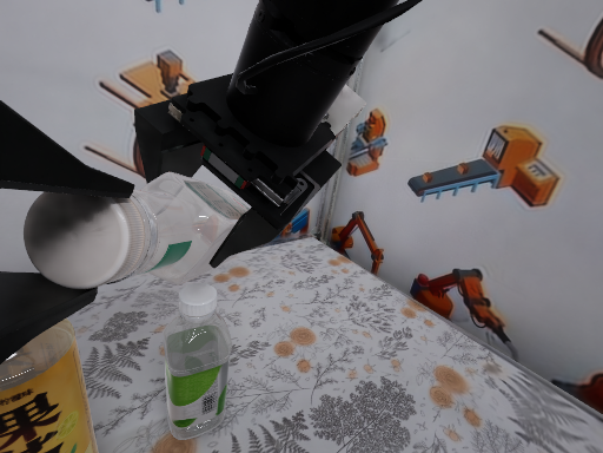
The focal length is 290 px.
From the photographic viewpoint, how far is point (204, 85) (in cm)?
16.6

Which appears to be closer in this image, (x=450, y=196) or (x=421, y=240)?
(x=450, y=196)

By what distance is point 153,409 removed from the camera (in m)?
0.323

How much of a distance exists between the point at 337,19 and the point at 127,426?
39.5cm

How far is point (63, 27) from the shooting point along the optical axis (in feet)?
1.293

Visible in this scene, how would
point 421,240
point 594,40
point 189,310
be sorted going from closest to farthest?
point 189,310, point 594,40, point 421,240

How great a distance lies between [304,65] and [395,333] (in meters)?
0.470

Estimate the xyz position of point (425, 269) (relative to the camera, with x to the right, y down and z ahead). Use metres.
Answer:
(0.273, 0.095, 0.646)

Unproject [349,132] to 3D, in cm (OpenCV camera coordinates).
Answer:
(12.2, -24.0, 75.3)

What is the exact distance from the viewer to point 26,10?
1.209 feet

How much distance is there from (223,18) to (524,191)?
1.939 ft

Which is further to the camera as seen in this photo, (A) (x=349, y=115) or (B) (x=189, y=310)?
(B) (x=189, y=310)

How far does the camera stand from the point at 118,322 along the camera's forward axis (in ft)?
1.401

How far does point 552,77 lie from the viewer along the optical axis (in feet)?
1.455

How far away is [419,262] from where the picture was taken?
2.148ft

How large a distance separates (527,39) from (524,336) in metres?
0.492

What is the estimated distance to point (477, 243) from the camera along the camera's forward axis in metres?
0.557
